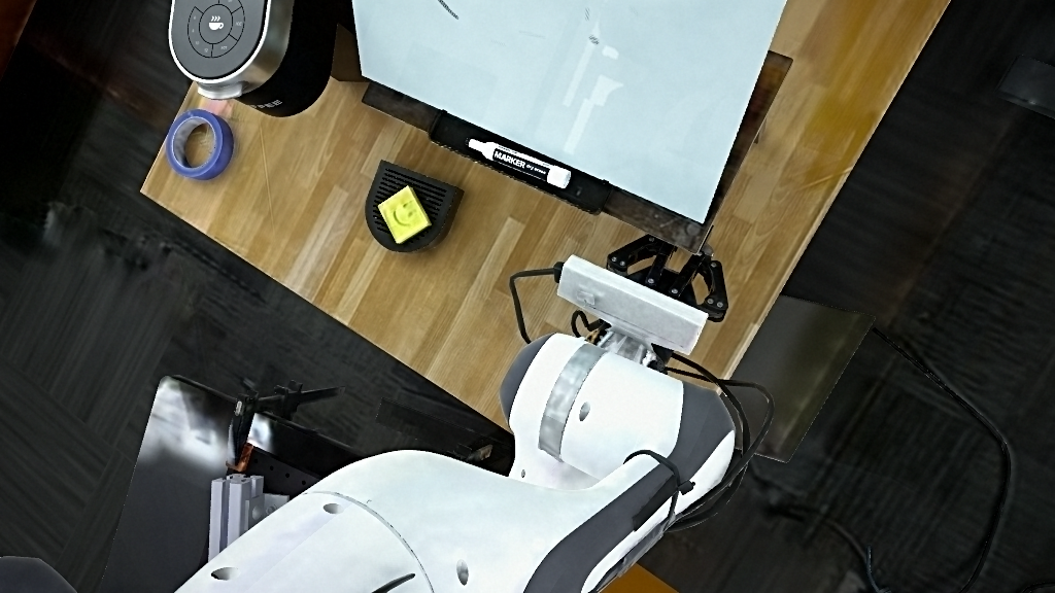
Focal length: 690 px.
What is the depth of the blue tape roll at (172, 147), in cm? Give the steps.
Real span ≈ 10.3 cm
Opposite edges: (188, 178), (210, 112)
Span in pixels = √((210 - 188)² + (178 - 112)²) = 70 px
Distance = focal length × real span / span in pixels = 690 × 10.3 / 70 = 101.5 cm
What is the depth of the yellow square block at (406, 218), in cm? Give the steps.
Real span ≈ 6.1 cm
Opposite edges: (393, 195), (415, 234)
Span in pixels = √((415 - 393)² + (234 - 195)²) = 45 px
Distance = focal length × real span / span in pixels = 690 × 6.1 / 45 = 93.5 cm
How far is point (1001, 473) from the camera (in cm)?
136.2
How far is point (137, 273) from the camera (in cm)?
200.2
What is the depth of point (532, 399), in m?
0.521
